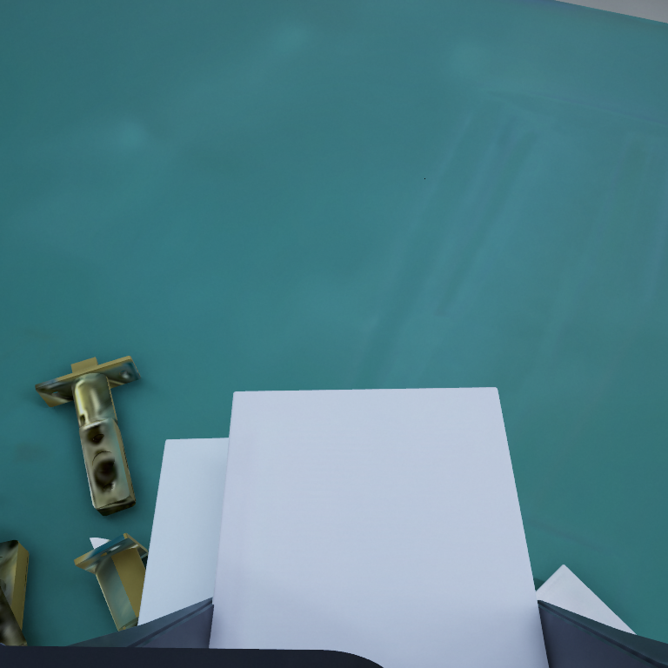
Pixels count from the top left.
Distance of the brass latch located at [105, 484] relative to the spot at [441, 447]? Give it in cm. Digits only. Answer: 25.4
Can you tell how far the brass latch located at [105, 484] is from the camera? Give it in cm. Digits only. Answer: 36.1
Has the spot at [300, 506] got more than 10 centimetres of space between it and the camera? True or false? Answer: True.
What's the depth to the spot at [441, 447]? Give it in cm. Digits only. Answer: 16.5
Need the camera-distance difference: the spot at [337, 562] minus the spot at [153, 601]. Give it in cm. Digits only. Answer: -4.5
